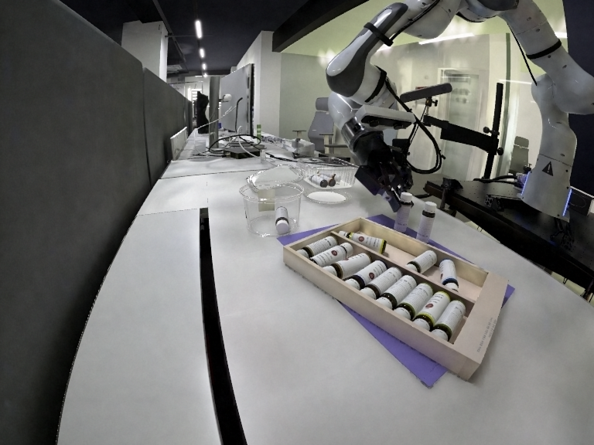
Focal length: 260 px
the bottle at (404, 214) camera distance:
18 in.
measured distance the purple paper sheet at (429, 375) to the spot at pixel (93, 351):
13 in.
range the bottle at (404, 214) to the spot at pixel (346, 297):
9 in.
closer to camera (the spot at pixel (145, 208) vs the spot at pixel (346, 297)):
The spot at pixel (346, 297).
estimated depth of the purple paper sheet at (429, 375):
8 in.
